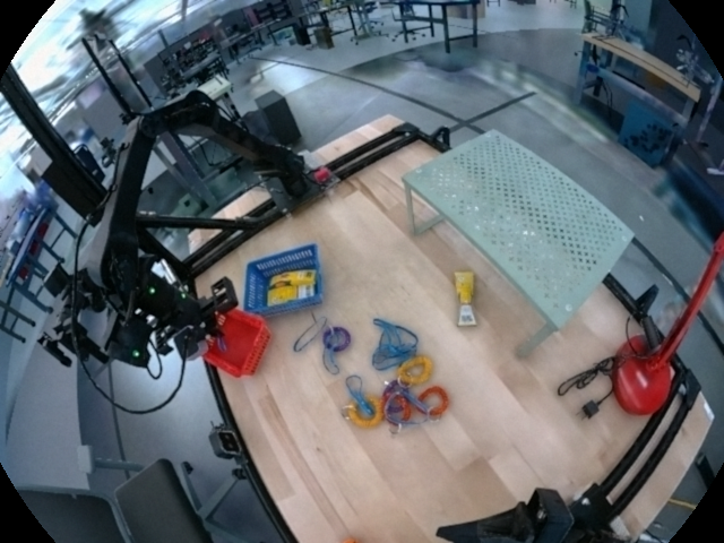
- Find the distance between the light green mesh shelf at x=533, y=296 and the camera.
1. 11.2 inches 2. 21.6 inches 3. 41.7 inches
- 1
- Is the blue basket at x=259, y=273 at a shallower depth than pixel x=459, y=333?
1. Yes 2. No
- 2
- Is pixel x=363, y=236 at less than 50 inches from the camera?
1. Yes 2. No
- 1
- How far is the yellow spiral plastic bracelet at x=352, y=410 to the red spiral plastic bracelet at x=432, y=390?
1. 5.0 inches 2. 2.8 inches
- 1
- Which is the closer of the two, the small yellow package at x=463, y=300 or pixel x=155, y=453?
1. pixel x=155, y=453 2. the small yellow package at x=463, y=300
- 2
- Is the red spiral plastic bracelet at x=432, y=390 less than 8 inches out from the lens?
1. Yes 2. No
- 2
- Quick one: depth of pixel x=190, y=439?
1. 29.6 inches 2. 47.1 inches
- 2
